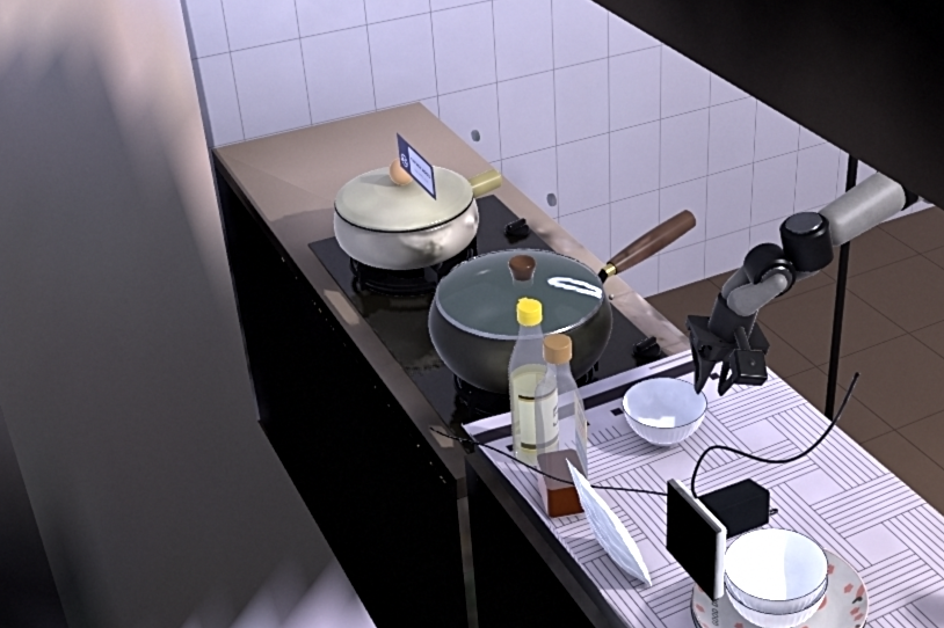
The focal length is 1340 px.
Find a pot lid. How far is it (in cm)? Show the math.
Location: (566, 294)
Opposite edges: (436, 294), (604, 294)
Span in pixels = 604 − 436 = 168 px
Physical span ≈ 24.9 cm
Distance from the camera = focal length × physical span ÷ span in pixels = 1340 × 24.9 ÷ 168 = 198.6 cm
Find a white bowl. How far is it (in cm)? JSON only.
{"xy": [662, 402], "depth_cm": 187.6}
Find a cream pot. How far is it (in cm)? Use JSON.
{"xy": [447, 245], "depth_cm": 225.8}
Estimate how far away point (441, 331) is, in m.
1.942
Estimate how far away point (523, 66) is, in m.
3.136
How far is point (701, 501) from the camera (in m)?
1.312
